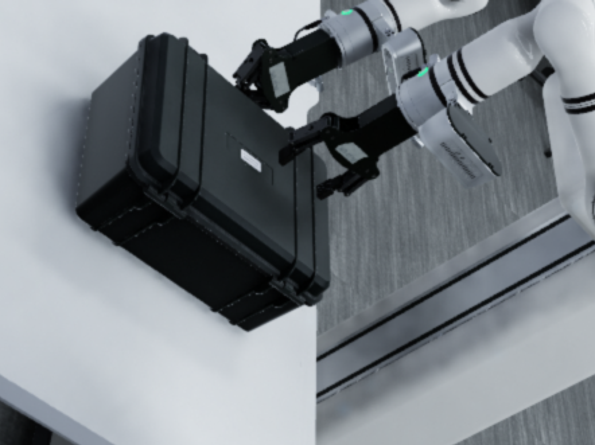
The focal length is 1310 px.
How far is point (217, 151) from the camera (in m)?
1.354
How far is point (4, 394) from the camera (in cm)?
116.4
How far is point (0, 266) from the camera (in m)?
1.207
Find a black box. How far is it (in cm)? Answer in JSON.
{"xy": [163, 135], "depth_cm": 128.5}
